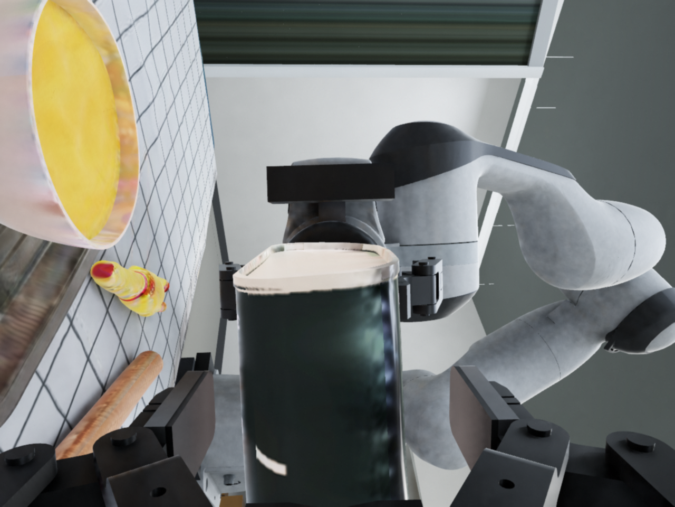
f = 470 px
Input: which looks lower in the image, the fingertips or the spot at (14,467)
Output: In the image, the spot at (14,467) appears lower than the fingertips.
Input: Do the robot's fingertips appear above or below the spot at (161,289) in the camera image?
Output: The robot's fingertips appear below the spot at (161,289) in the camera image.
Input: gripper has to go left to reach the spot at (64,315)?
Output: yep
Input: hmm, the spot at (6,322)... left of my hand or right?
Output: Hmm, left.
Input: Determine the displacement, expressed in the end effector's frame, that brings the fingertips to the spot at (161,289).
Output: It's 149mm left, 24mm down and 267mm forward in the gripper's frame.
